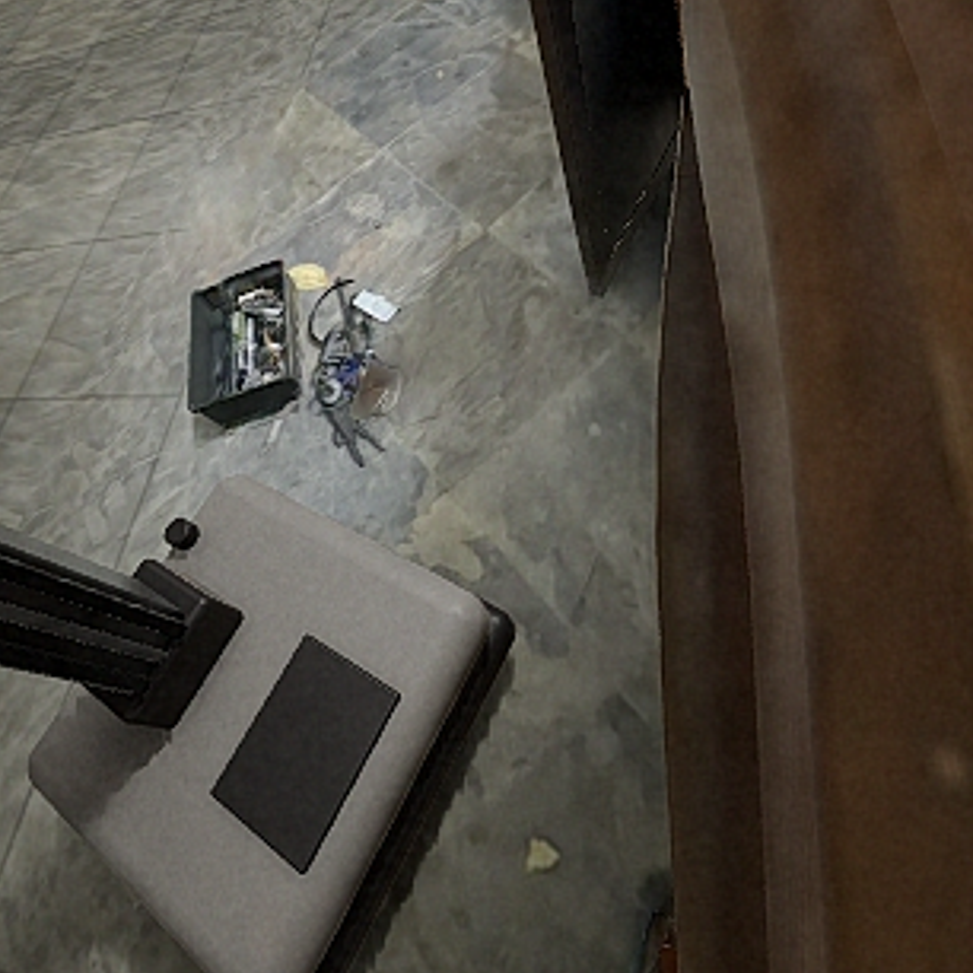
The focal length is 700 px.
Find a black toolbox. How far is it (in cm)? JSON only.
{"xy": [205, 389], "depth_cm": 134.3}
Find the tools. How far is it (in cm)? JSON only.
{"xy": [246, 364], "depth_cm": 133.9}
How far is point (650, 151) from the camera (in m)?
1.200
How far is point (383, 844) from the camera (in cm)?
80.2
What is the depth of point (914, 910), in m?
0.074
